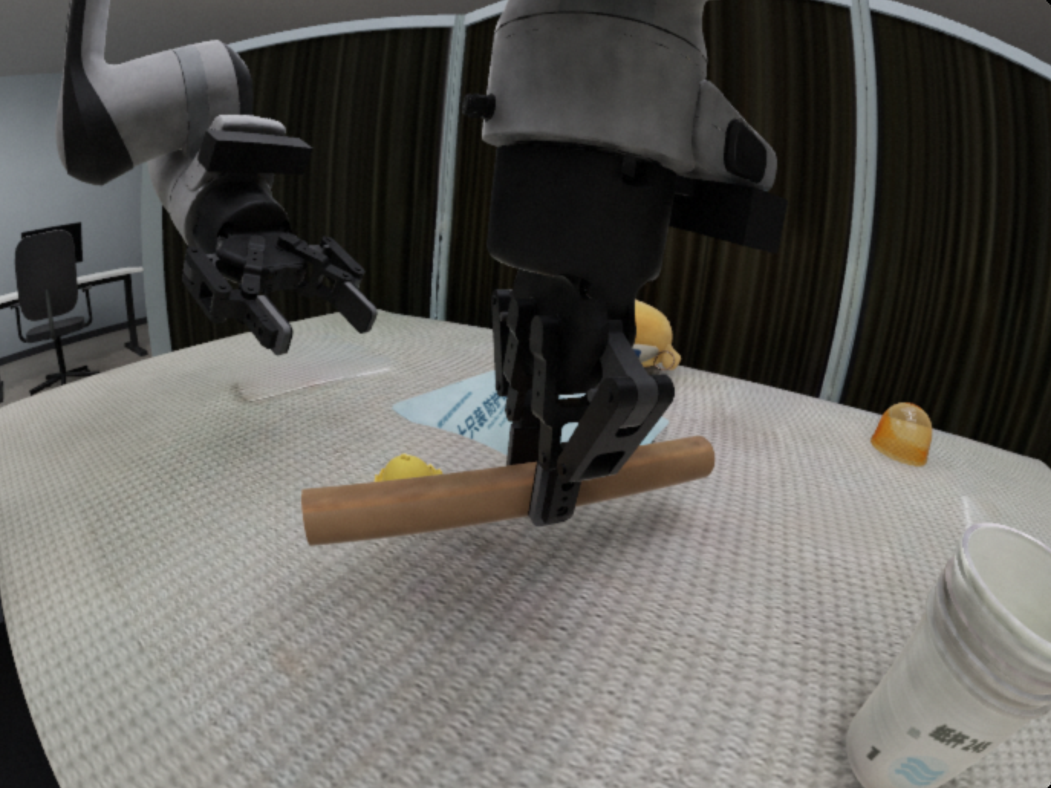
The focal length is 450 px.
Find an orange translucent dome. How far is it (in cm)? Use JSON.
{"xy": [911, 421], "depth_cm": 36.6}
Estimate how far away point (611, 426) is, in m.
0.154
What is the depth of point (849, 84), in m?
0.479
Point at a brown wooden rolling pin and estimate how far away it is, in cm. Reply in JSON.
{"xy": [351, 514], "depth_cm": 19.0}
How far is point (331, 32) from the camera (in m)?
0.772
